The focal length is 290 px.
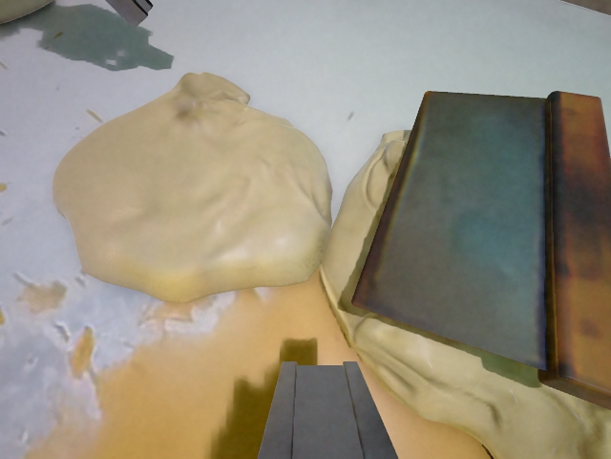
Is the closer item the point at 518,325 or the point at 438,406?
the point at 518,325

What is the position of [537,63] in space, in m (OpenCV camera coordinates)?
(0.279, -0.200, 0.354)

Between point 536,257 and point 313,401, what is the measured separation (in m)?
0.143

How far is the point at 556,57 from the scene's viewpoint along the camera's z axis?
1.177ft

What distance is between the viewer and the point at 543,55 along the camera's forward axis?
14.19 inches

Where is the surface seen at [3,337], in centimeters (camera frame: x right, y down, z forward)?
(-21.7, 7.7, 21.1)

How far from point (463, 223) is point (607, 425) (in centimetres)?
11.9

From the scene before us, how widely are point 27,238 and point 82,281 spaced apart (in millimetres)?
70

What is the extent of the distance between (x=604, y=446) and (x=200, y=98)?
1.217 feet

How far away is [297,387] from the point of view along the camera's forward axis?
7.6 cm

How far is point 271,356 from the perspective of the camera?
0.205 m

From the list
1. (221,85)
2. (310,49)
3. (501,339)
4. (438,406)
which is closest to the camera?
(501,339)

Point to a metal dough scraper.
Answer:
(539, 199)

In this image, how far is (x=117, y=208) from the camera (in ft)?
0.744

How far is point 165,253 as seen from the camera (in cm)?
21.5

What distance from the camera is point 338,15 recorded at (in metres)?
0.402

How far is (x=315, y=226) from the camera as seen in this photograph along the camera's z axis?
0.741ft

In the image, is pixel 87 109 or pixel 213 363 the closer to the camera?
pixel 213 363
